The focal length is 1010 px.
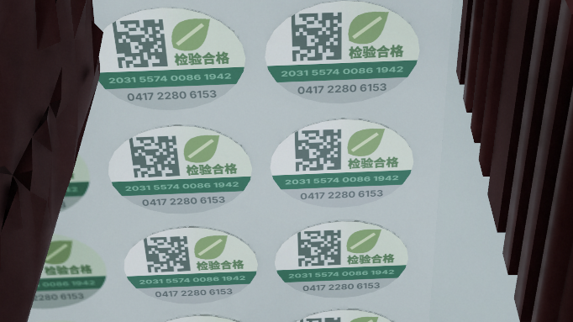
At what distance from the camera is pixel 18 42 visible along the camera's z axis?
0.057 meters

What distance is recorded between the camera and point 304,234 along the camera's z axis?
174mm

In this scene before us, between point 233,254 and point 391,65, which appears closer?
point 391,65

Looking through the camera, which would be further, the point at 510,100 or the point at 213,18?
the point at 213,18

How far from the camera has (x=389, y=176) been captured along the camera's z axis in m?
0.167

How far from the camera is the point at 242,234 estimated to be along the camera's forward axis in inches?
6.85

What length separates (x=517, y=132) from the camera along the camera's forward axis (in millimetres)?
61

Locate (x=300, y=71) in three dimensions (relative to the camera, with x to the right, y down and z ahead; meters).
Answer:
(0.002, -0.014, 0.155)

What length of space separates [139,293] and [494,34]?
0.415 ft

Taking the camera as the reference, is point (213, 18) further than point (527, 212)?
Yes

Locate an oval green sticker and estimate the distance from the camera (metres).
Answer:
(181, 71), 0.154 metres

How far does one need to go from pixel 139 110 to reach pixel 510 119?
0.104m

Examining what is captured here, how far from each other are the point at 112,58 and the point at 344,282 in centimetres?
5.9

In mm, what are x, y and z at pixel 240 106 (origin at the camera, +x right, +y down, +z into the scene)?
(-7, -9, 158)

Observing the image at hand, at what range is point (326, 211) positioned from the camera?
0.562 feet

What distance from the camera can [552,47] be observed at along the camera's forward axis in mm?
53

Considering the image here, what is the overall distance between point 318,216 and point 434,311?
0.032 meters

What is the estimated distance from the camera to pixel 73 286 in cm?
18.0
